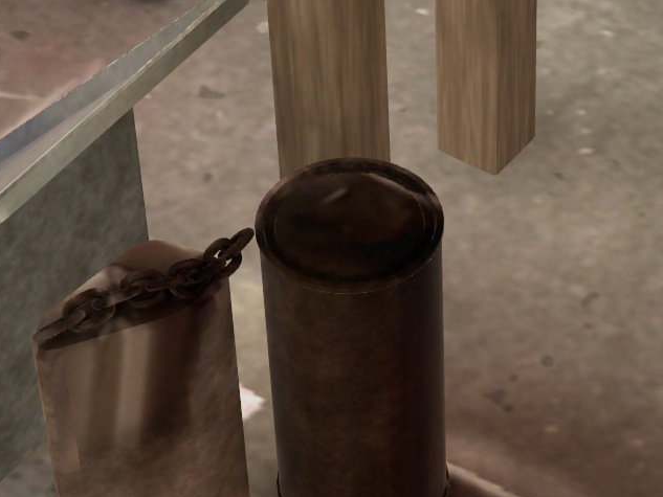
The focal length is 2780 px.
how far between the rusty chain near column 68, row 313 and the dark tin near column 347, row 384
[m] about 0.16 m
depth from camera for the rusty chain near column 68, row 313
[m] about 1.42 m
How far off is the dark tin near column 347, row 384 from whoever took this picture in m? about 1.48 m
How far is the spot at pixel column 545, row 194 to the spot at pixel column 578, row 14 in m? about 0.18 m
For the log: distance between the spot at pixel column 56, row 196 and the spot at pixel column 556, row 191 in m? about 0.38 m
